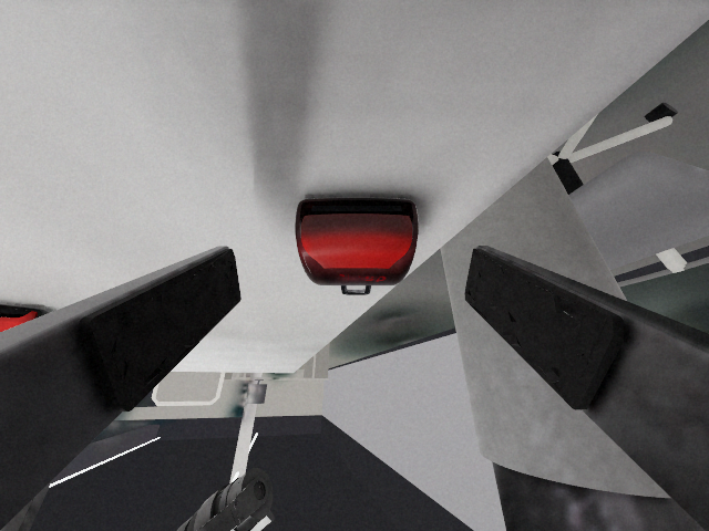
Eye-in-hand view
- How far away from the viewer does pixel (150, 17) sit?
- Approximately 5.2 cm.
- For this image, determine the depth of pixel (62, 276).
- Approximately 17.7 cm.
- Of pixel (686, 304) and pixel (576, 523), which lies nearer to the camera?
- Pixel (576, 523).
- Is pixel (402, 227) less than 7 cm from the camera? Yes or no?
- No.
